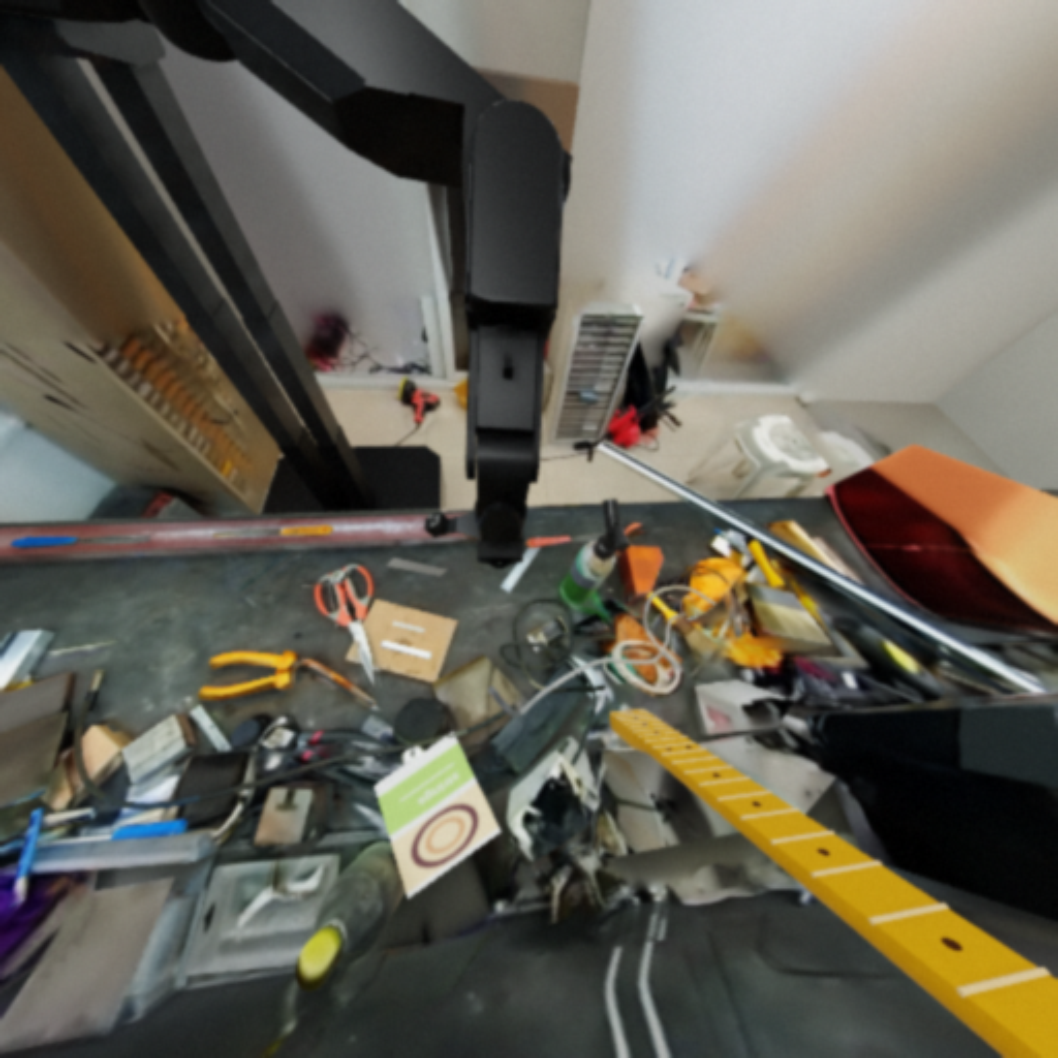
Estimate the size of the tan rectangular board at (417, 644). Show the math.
Physical size ≈ 13.6 cm
Edges: (365, 630), (446, 652)
Apparent size = √((446 - 365)² + (652 - 630)²) = 84 px
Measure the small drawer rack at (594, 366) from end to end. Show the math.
Physical size ≈ 64.7 cm
Edges: (582, 442), (608, 301)
Apparent size = √((608 - 582)² + (442 - 301)²) = 143 px
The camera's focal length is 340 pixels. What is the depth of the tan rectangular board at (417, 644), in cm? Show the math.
Distance = focal length × physical size / apparent size = 340 × 13.6 / 84 = 55.0 cm
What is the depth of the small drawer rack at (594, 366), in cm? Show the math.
Distance = focal length × physical size / apparent size = 340 × 64.7 / 143 = 153.8 cm
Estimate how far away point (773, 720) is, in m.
0.519
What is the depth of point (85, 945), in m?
0.336
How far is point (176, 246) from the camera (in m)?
0.558
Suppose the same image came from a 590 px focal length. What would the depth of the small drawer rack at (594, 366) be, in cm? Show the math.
Distance = focal length × physical size / apparent size = 590 × 64.7 / 143 = 266.9 cm
